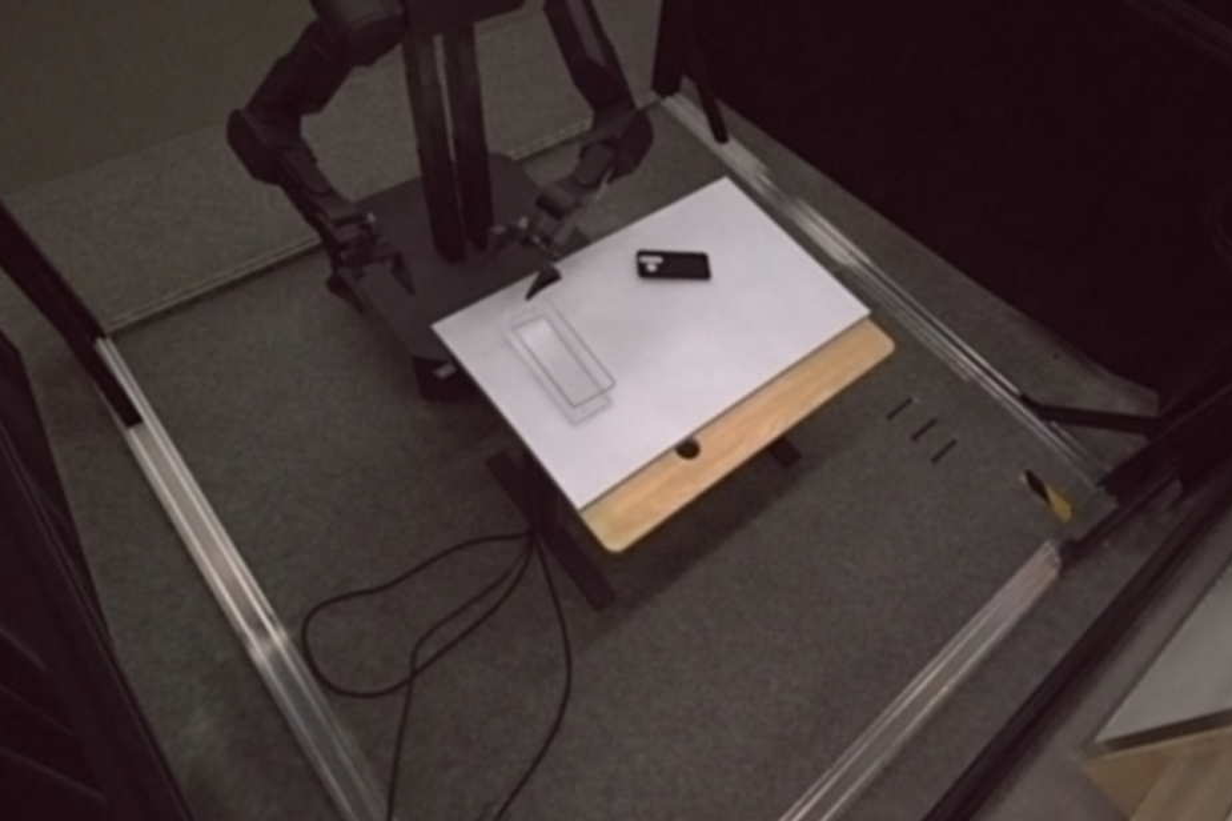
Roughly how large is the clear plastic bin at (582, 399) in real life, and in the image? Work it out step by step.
True size: about 26.8 cm
Edge pixels: (518, 305), (599, 411)
Apparent size = sqrt((599 - 518)^2 + (411 - 305)^2) = 133 px
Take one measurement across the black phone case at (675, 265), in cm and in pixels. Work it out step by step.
True size: about 16.4 cm
Edge pixels: (636, 263), (709, 267)
Apparent size = sqrt((709 - 636)^2 + (267 - 263)^2) = 73 px
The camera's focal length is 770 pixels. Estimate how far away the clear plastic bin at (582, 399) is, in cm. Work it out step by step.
Depth = focal length * true size / apparent size = 770 * 26.8 / 133 = 155.2 cm
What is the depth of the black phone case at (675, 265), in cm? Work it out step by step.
Depth = focal length * true size / apparent size = 770 * 16.4 / 73 = 173.0 cm
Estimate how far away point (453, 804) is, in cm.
165.2
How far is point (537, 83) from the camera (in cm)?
295.1
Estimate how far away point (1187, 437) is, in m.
1.951
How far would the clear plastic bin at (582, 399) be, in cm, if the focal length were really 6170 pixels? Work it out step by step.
Depth = focal length * true size / apparent size = 6170 * 26.8 / 133 = 1243.3 cm
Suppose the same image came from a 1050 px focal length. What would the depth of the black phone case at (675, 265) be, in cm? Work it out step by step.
Depth = focal length * true size / apparent size = 1050 * 16.4 / 73 = 235.9 cm
